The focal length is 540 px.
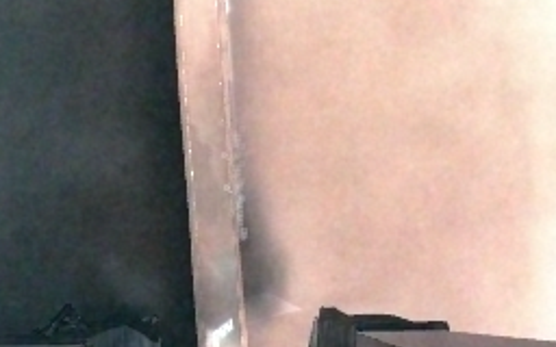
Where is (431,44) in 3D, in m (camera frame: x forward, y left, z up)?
(0.115, -0.033, 0.028)

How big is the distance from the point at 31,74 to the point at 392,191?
0.074 m

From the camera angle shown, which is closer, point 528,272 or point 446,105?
point 446,105

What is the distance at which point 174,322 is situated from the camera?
100 mm

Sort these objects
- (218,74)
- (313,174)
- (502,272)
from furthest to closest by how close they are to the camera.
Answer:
(502,272)
(313,174)
(218,74)

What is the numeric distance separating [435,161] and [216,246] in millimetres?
57

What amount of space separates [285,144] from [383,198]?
0.027 m

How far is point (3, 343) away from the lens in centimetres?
6.8

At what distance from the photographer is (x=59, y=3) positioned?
8.3cm

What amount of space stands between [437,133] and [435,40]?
0.021m

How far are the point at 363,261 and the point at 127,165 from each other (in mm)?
54

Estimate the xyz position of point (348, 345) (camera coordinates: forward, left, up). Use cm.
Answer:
(7.2, -0.9, -2.2)

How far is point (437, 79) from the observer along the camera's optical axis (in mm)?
117

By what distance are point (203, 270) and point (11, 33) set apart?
0.047 meters

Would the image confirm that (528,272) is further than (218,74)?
Yes

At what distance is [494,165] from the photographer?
12.9 centimetres

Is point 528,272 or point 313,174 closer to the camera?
point 313,174

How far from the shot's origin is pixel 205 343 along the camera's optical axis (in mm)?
90

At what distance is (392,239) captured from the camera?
118 mm

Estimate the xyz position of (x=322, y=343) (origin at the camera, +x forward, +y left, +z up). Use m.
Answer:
(0.085, -0.007, -0.026)

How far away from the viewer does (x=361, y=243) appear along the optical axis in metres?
0.115

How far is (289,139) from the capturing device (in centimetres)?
10.3

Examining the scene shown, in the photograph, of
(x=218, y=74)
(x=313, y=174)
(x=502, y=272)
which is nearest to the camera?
(x=218, y=74)
